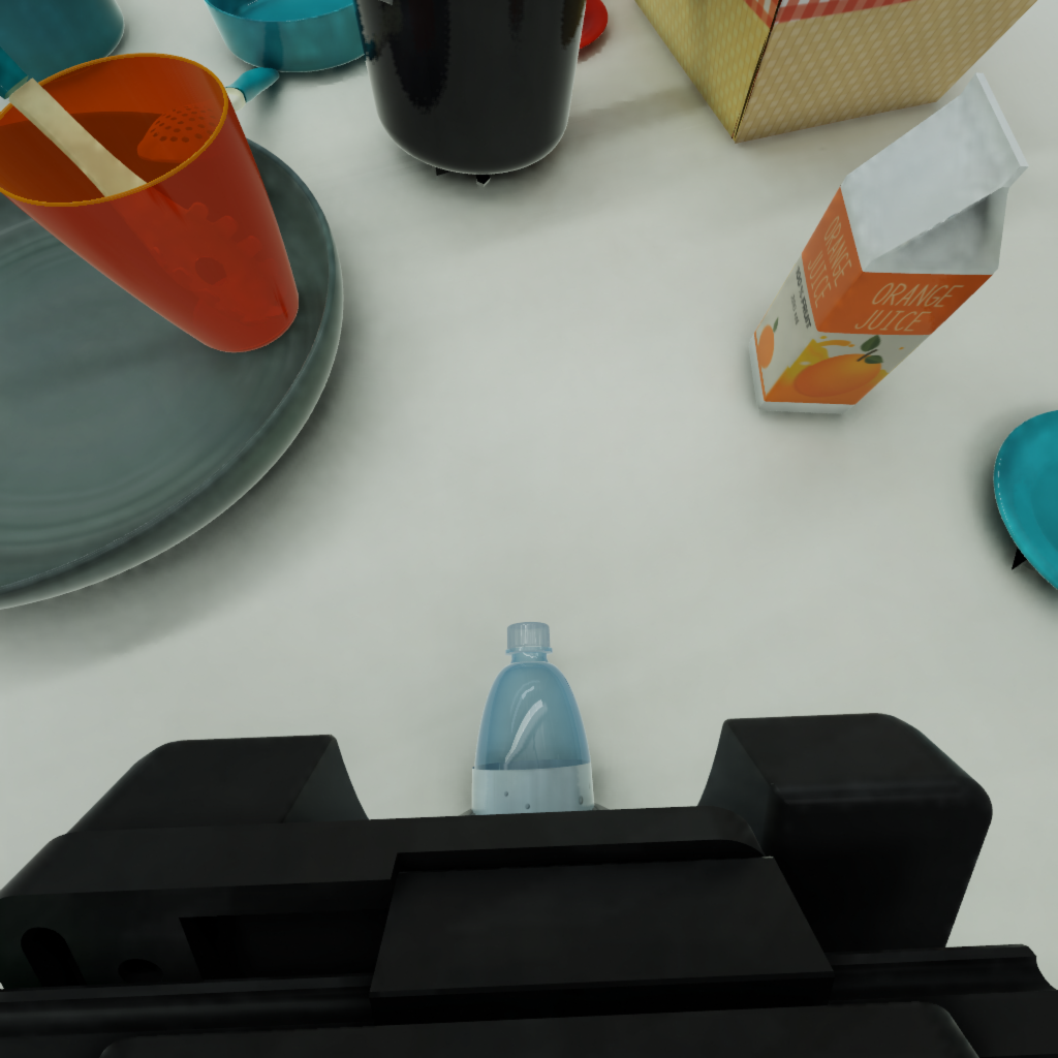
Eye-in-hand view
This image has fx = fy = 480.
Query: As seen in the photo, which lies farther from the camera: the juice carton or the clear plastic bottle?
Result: the juice carton
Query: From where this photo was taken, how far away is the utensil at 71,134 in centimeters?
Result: 16.9 cm
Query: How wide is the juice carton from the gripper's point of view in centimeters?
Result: 5.7 cm
